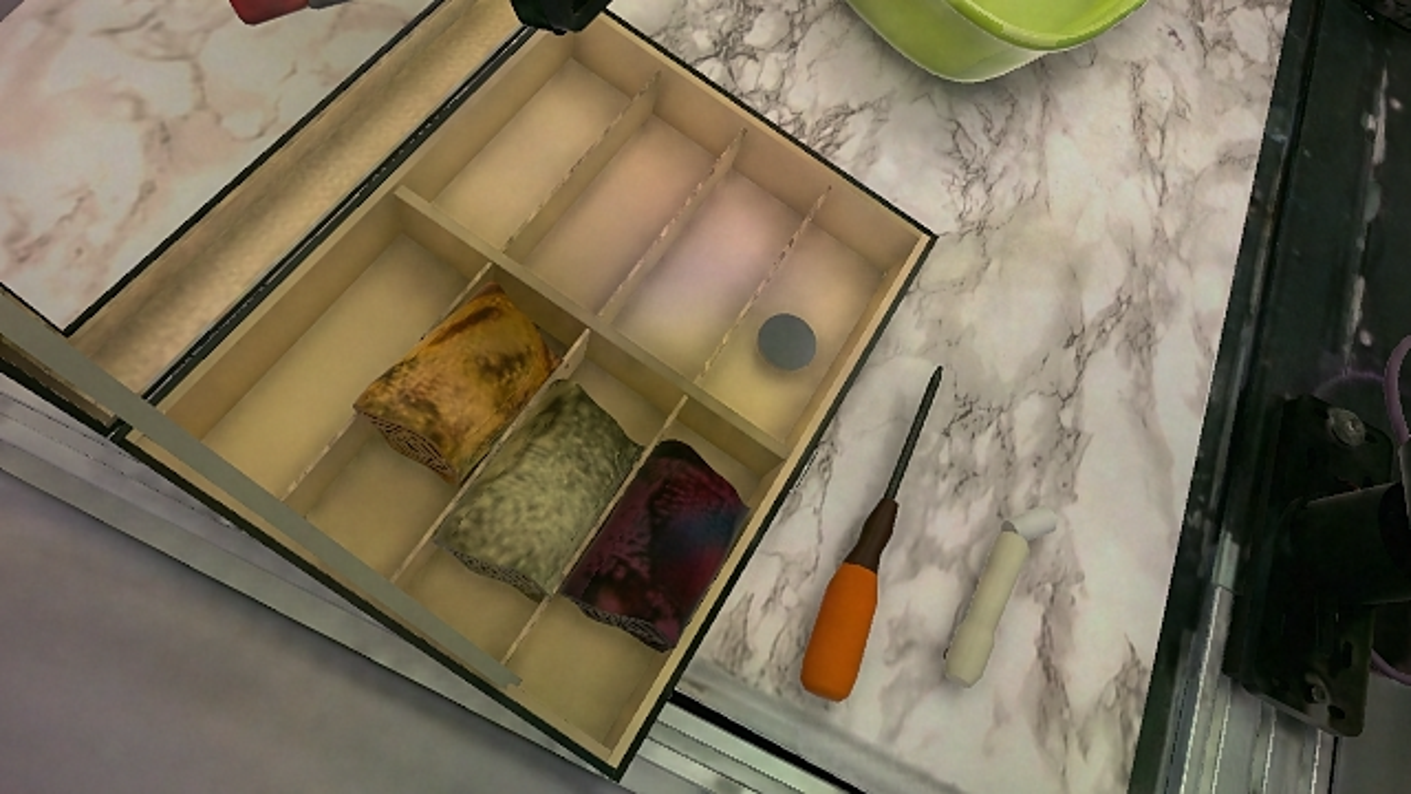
the rolled grey-green tie near (585, 466) grip opening: 5.3 centimeters
the rolled golden-orange patterned tie near (455, 417) grip opening: 5.3 centimeters
the rolled grey-green tie near (585, 466) ↔ the rolled golden-orange patterned tie near (455, 417) distance: 5.9 centimeters
the rolled golden-orange patterned tie near (455, 417) depth estimate: 35.0 centimeters
